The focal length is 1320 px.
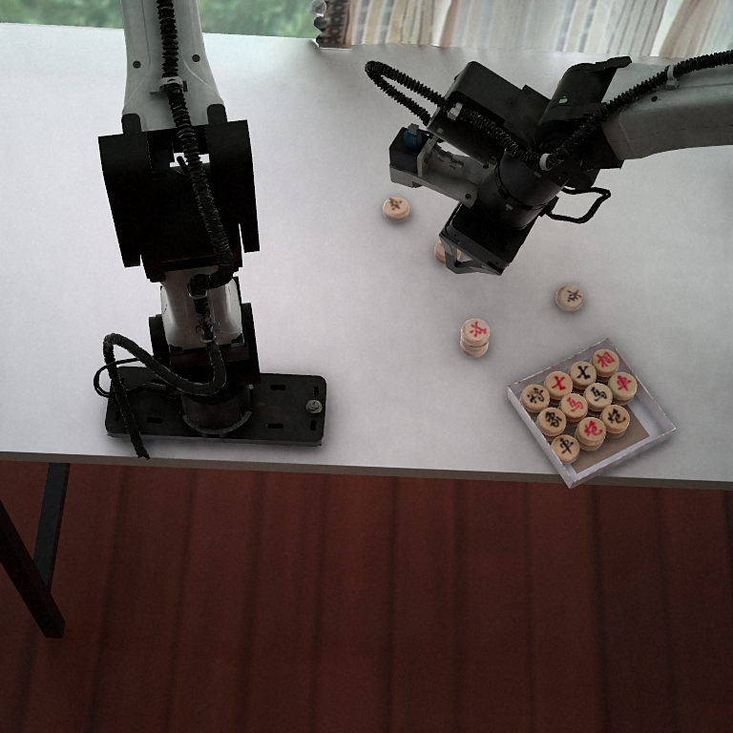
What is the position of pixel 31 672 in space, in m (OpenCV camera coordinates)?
(-0.464, 0.424, 1.831)

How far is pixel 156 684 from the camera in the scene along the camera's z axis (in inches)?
71.98

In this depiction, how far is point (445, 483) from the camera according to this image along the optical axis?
6.527 feet

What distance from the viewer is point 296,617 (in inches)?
74.05

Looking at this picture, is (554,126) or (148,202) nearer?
(148,202)

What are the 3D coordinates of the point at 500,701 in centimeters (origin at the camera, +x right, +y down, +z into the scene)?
(18.6, 46.4, 183.3)

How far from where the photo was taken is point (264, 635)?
186.7 centimetres

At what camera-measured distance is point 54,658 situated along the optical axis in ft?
6.04

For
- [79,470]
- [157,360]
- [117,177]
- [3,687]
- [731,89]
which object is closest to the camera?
[117,177]

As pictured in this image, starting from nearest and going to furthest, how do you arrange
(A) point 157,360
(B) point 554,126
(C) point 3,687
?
(B) point 554,126, (A) point 157,360, (C) point 3,687

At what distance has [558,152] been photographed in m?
1.01

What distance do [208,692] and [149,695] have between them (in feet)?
0.27

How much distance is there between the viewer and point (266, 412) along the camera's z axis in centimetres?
121.3

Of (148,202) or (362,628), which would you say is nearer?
(148,202)

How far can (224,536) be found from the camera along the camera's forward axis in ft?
6.35

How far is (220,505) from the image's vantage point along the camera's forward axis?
196.1cm

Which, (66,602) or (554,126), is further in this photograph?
(66,602)

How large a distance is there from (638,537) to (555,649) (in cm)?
21.8

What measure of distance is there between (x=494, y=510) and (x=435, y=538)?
0.10 metres

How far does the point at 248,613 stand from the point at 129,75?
1201 mm

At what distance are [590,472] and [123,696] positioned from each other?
2.962 ft

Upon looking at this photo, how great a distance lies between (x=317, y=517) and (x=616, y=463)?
819 mm

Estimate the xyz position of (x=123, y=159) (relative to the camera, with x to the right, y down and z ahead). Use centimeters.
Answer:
(-14.5, -12.4, 79.0)
